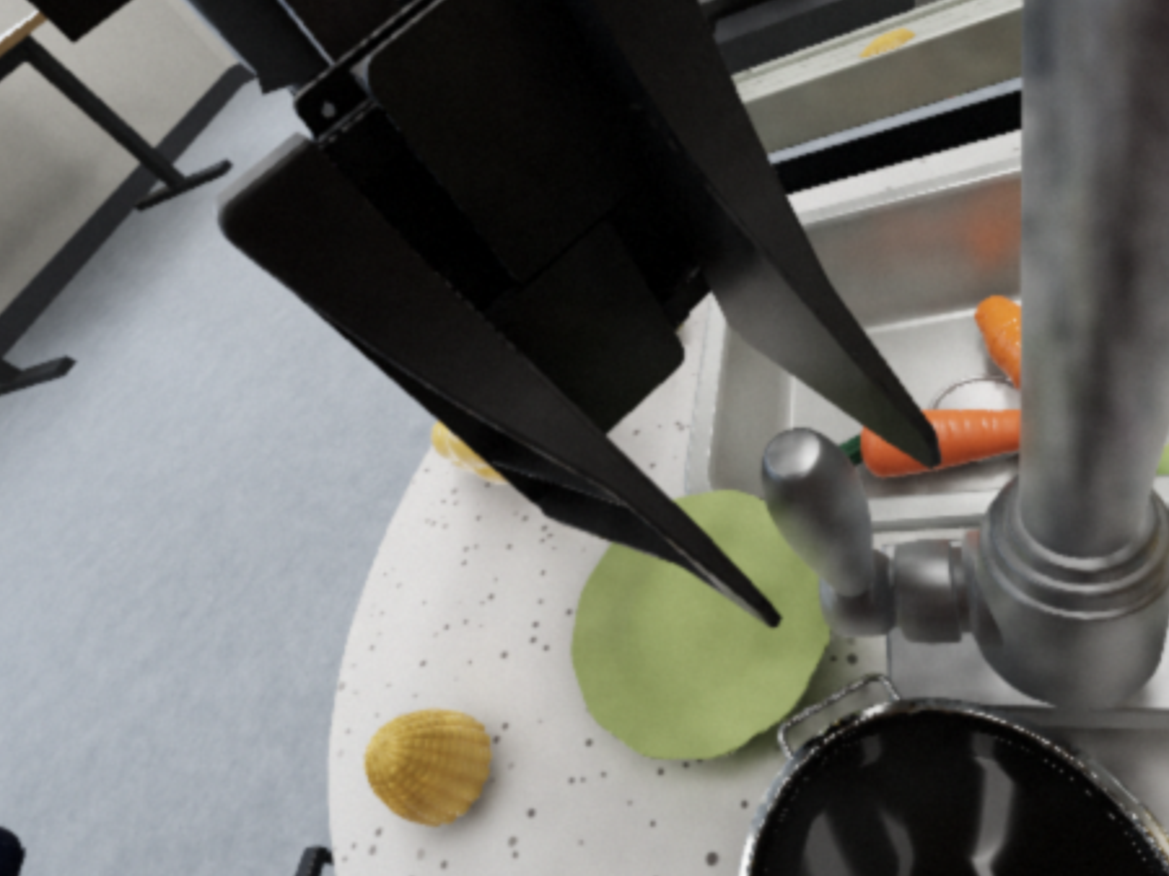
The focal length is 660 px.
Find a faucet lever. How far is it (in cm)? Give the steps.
Pixel: (833, 522)
Edges: (795, 551), (870, 514)
Span in pixels = sqrt((870 - 795)^2 + (551 - 514)^2) = 84 px
Physical span: about 1.8 cm
Depth = focal length * physical span / span in pixels = 660 * 1.8 / 84 = 14.1 cm
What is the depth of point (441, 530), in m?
0.33
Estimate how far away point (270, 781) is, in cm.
100.9
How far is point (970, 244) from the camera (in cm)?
33.1
